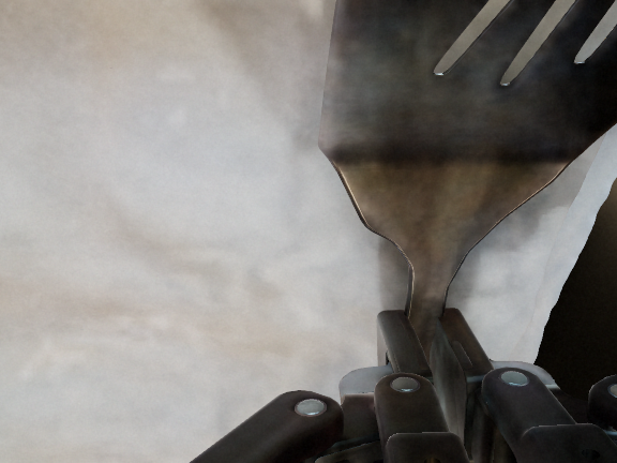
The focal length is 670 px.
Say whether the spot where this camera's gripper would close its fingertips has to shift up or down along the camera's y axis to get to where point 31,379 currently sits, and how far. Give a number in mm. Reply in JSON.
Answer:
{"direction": "down", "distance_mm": 20}

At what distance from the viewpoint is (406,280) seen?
0.558 ft

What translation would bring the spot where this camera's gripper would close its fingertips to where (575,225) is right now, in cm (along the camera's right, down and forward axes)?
(4.3, -3.0, 0.4)

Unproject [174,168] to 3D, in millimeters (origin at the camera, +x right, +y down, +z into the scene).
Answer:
(-31, -15, 156)

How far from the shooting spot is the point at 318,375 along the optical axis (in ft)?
0.700

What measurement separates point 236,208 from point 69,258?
0.049 metres

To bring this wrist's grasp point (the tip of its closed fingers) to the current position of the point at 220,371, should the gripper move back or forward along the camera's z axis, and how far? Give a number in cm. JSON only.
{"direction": "forward", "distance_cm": 5.0}

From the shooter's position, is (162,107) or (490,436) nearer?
(490,436)

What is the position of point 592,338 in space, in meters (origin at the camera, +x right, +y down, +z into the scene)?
(0.103, 0.039, 0.239)

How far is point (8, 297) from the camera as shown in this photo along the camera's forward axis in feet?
0.615

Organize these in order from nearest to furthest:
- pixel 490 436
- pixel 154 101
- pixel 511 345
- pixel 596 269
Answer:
pixel 490 436, pixel 154 101, pixel 511 345, pixel 596 269

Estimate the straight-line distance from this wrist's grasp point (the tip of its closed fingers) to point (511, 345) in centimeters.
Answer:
2.7

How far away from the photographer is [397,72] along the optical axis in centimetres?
9.6

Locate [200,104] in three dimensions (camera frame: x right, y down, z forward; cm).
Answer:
(-2.4, -2.8, 14.7)

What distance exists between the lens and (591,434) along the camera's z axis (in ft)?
0.344

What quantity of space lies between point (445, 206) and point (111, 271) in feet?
0.303

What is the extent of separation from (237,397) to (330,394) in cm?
3.4

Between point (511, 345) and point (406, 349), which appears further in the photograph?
point (511, 345)

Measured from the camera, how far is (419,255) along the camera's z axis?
148 mm

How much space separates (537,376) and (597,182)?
0.192 ft

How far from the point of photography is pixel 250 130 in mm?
150

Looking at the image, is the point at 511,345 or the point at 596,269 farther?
the point at 596,269

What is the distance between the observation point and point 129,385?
0.754 ft

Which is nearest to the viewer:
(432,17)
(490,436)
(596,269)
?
(432,17)

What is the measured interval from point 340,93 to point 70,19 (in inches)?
2.57

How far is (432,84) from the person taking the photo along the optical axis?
0.328ft
